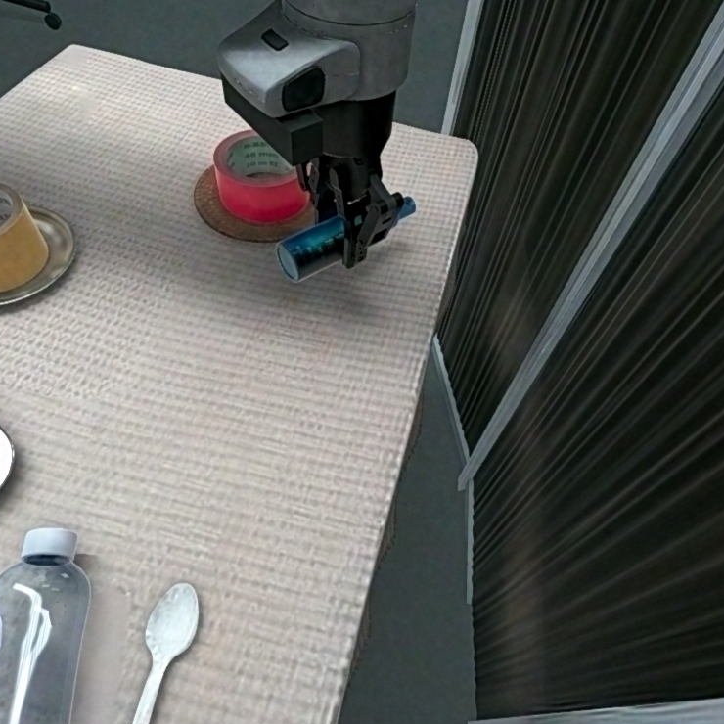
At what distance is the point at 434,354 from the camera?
1303mm

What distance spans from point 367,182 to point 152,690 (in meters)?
0.389

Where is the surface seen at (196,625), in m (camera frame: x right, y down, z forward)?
(-0.113, 0.179, 0.350)

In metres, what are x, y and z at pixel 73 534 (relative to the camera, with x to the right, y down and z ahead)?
(-0.196, 0.118, 0.356)

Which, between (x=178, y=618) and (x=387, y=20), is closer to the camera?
(x=387, y=20)

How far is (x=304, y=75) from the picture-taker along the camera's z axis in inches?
13.25

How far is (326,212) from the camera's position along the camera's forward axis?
515 millimetres

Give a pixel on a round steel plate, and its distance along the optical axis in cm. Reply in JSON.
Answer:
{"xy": [64, 255], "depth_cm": 53.9}

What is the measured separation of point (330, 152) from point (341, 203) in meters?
0.053

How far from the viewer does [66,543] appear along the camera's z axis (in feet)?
1.139

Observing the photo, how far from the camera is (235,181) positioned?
553 millimetres

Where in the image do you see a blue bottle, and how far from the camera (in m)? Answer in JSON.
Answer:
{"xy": [327, 252], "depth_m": 0.496}

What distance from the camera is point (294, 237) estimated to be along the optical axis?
1.610 feet

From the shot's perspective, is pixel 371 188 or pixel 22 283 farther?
pixel 22 283

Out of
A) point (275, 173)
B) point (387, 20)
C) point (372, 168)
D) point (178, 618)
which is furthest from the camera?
point (275, 173)

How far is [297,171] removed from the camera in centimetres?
50.2

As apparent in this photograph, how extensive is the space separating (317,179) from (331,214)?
0.181ft

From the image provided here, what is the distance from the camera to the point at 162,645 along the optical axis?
34.5 centimetres

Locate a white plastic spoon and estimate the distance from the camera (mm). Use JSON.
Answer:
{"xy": [175, 616], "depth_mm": 358}

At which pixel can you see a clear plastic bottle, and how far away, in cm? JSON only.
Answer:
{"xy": [51, 606], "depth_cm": 31.2}

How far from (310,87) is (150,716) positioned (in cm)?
40.7
